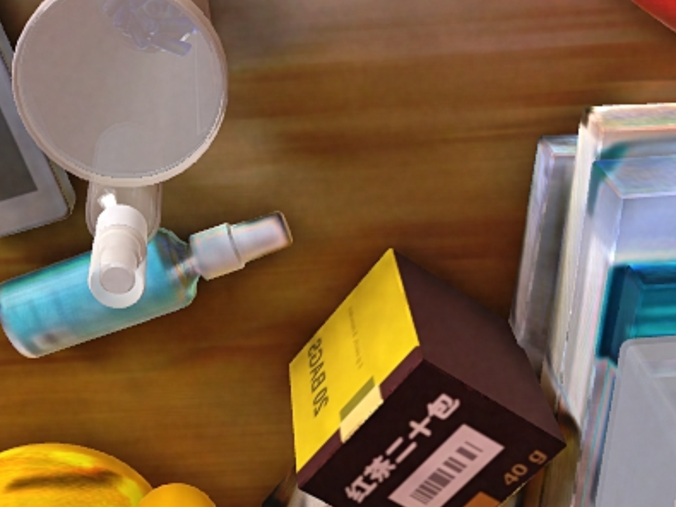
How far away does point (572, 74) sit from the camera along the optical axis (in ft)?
1.336

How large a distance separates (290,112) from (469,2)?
83 millimetres

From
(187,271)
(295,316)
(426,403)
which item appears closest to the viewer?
(426,403)

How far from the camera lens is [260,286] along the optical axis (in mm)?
443

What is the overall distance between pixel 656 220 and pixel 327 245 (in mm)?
143

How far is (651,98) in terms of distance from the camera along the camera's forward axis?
1.363 ft

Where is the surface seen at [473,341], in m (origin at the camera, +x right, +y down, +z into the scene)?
(0.057, 0.038, 0.410)

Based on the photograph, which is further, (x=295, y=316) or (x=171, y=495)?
(x=295, y=316)

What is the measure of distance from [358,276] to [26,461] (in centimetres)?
17.7

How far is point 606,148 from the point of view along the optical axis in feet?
1.223

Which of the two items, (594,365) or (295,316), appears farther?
(295,316)

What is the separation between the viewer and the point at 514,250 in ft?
1.461

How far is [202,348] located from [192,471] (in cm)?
8.0

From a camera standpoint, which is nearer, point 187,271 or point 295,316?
point 187,271

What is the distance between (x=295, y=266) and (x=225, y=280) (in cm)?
3.3

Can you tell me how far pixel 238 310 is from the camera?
17.65 inches

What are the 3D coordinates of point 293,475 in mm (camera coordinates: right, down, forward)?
(-23, 115, 490)

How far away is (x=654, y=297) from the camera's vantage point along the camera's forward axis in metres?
0.351

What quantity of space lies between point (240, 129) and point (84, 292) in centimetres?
9.7

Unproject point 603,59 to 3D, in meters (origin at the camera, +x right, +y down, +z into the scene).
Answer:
(0.107, -0.079, 0.405)

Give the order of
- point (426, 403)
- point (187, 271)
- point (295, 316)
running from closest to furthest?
point (426, 403)
point (187, 271)
point (295, 316)

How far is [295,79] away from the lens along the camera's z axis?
0.397 metres

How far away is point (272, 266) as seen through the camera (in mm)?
438
